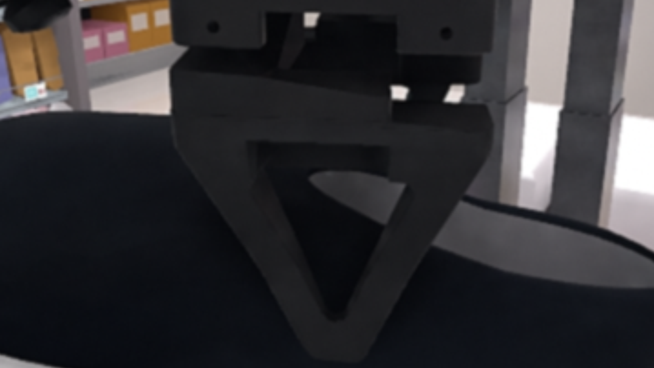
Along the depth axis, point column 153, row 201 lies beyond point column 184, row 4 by 43 millimetres.
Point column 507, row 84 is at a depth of 655 millimetres.
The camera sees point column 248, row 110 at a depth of 145 millimetres.
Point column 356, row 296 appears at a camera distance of 179 millimetres.
